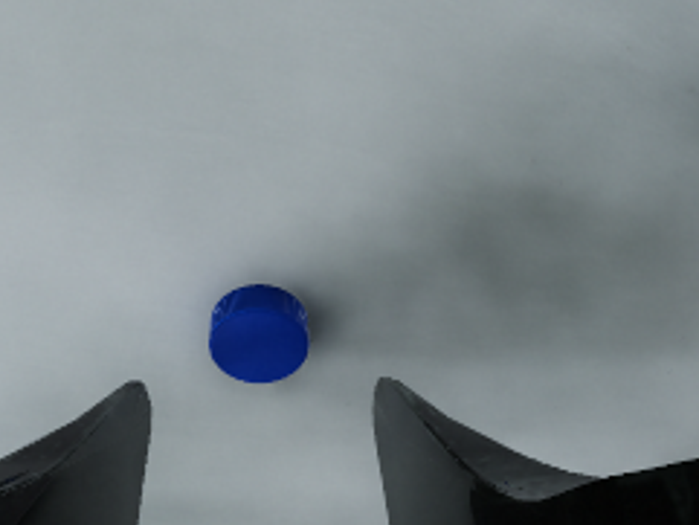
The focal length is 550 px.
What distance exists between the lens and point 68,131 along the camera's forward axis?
12.6cm

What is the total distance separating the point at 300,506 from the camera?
0.23 metres

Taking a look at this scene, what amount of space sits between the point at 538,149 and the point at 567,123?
0.01 m

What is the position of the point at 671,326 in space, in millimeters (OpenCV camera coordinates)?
(129, 21, 193)

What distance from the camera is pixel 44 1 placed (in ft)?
0.35

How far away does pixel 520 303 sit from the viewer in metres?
0.18

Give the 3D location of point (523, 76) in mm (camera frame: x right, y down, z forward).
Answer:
(46, -49, 135)

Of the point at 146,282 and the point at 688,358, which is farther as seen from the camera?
the point at 688,358

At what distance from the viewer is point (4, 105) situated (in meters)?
0.12

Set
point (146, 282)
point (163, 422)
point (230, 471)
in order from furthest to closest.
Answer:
point (230, 471) → point (163, 422) → point (146, 282)

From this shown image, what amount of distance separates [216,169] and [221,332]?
4.7 cm

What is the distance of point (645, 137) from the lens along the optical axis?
14.8cm

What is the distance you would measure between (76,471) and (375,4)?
12.0cm

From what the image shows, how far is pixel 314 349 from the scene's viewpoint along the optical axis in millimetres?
177

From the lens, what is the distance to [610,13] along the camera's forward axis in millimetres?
127

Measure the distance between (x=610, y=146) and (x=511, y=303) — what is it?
0.197 feet

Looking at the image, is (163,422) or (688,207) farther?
(163,422)
